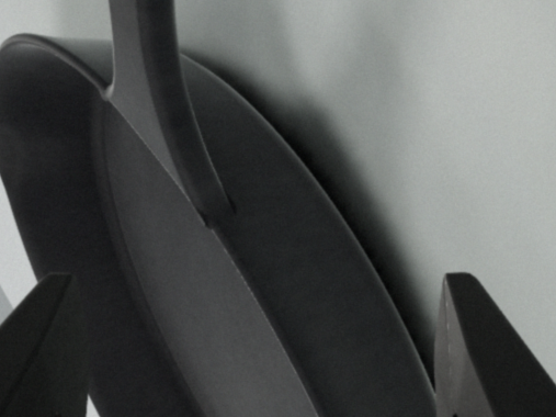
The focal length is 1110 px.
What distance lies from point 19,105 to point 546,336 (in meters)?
0.20

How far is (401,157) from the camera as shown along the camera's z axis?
219 mm

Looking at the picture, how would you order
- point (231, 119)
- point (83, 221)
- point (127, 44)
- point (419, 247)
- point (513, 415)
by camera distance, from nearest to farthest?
point (513, 415) → point (127, 44) → point (419, 247) → point (231, 119) → point (83, 221)

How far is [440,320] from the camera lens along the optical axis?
0.12 meters

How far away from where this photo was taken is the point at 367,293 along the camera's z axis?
23.7cm

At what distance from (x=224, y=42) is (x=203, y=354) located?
142 mm

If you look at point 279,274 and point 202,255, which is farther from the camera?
point 202,255

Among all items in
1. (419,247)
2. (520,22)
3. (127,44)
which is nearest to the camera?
(520,22)

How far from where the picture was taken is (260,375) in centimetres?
33.5

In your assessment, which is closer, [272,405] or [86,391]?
[86,391]

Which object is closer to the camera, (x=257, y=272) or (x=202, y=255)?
(x=257, y=272)

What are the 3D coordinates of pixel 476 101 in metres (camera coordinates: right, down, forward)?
(0.034, -0.018, 0.190)

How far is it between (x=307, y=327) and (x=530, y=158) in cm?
6.2

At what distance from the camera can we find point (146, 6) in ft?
0.62

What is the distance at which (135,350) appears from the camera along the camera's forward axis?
413 mm

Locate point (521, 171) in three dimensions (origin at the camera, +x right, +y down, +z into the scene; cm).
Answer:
(4.1, -0.6, 18.7)

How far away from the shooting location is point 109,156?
370mm

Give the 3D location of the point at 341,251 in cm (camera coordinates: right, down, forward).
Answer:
(1.4, 0.9, 23.8)

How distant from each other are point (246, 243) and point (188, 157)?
0.02 m

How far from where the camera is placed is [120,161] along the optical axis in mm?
362

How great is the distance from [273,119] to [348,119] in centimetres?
3.4

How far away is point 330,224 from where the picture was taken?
0.788ft
